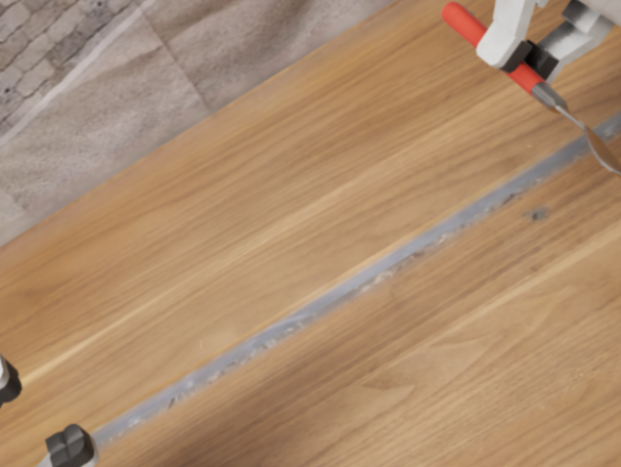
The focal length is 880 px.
In the comparison between the spot at pixel (x=60, y=375) and the spot at pixel (x=561, y=410), the closer to the camera is the spot at pixel (x=561, y=410).
The distance between the camera and the fork at (x=533, y=86) comes out to 16.4 inches.
Looking through the camera, the spot at pixel (x=514, y=287) is about 24.6 inches away.
